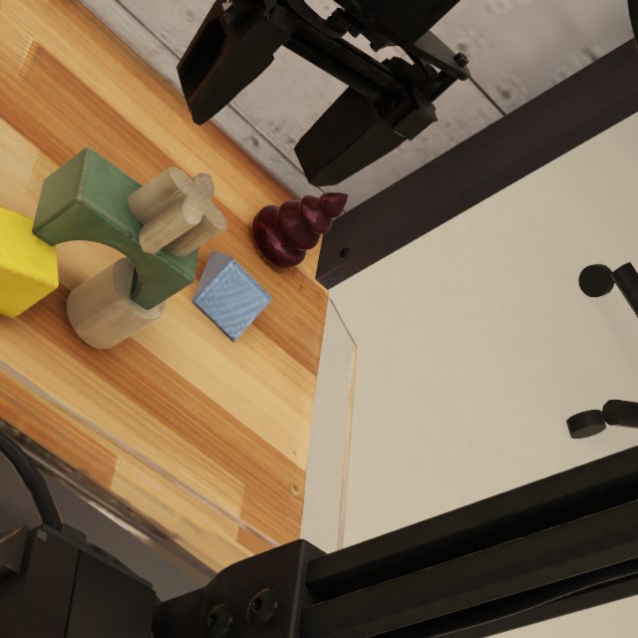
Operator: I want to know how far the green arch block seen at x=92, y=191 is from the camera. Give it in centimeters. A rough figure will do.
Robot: The green arch block seen at x=92, y=191 sits about 54 centimetres away.
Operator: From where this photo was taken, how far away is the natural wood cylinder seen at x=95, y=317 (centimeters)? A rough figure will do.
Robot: Depth: 58 centimetres.
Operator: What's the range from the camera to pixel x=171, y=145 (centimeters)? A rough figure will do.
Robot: Depth: 70 centimetres.
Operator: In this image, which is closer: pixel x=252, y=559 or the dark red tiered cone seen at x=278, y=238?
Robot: That would be pixel x=252, y=559.
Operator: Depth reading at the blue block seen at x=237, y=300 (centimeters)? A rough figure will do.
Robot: 67 centimetres, roughly.
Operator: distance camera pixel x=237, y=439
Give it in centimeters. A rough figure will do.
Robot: I'd say 64 centimetres.
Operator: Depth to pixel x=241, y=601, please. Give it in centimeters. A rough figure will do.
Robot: 32 centimetres from the camera.
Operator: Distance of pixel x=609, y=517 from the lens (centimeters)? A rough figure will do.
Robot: It's roughly 26 centimetres from the lens.
